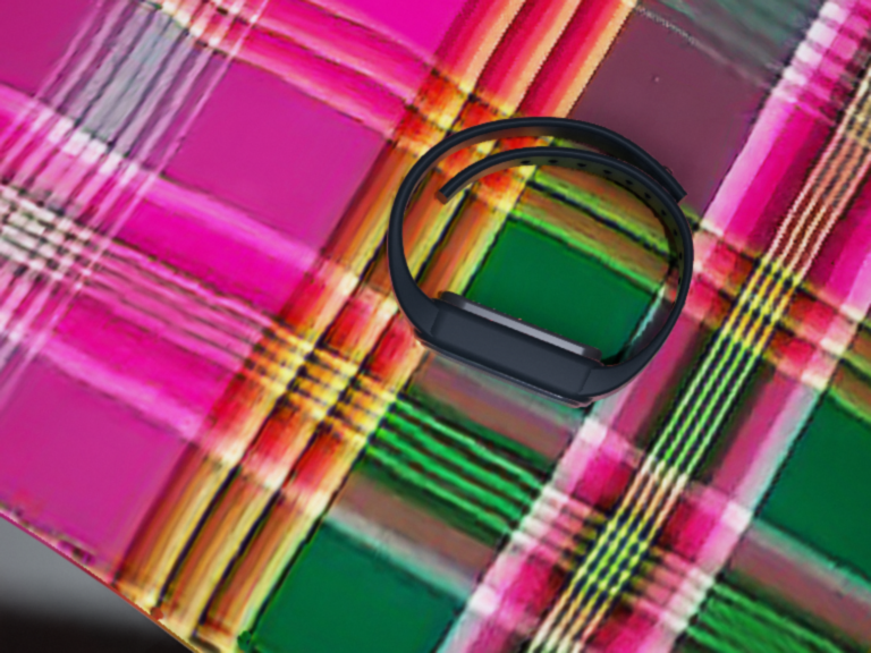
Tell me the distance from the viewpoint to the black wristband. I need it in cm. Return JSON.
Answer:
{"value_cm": 31.4}
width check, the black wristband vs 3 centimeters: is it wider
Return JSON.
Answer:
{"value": true}
